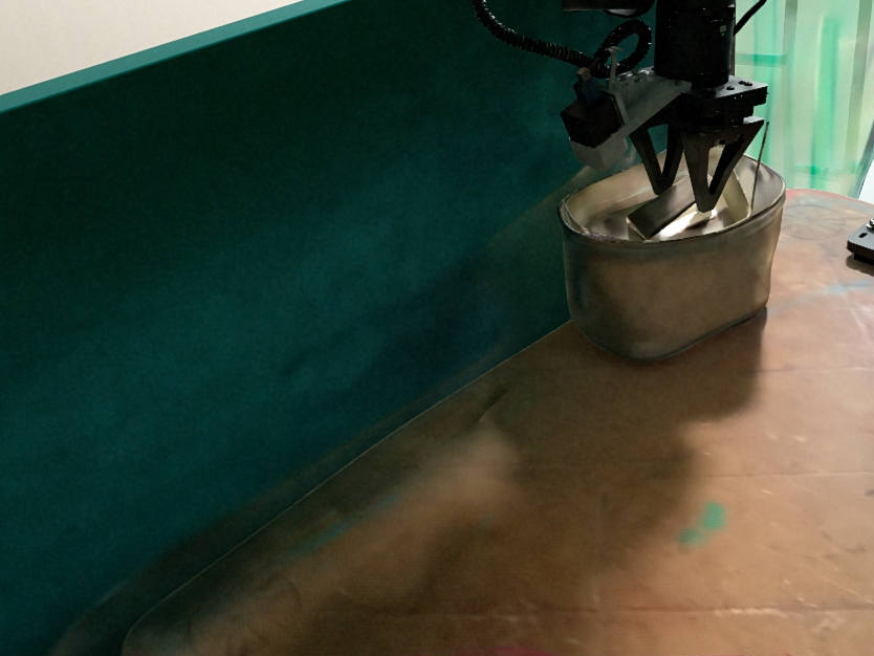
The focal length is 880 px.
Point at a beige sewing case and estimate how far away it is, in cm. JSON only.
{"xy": [636, 288], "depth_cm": 70.5}
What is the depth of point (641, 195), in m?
0.78
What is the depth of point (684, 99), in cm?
64.0
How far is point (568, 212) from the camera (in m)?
0.71
